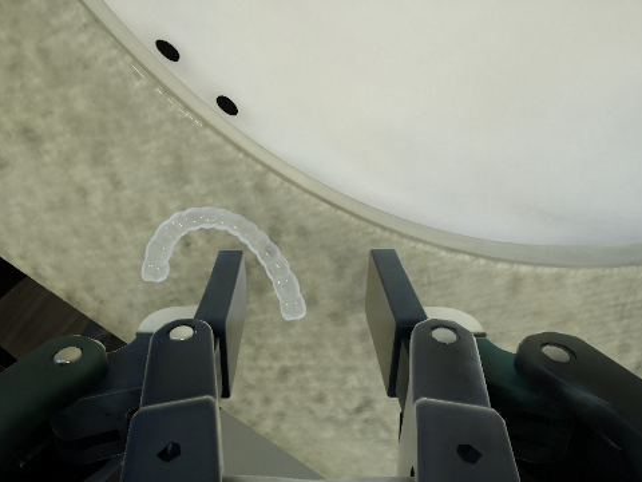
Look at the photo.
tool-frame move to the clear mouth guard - 0.005 meters left; 0.028 meters down; 0.033 meters forward
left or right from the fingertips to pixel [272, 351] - Left
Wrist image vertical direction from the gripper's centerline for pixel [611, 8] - Up
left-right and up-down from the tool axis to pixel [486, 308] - 0.075 meters right; 0.037 meters down
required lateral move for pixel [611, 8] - Right
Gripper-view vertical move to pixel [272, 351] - Down
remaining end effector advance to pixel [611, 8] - 0.161 meters
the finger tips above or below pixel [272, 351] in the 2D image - Above
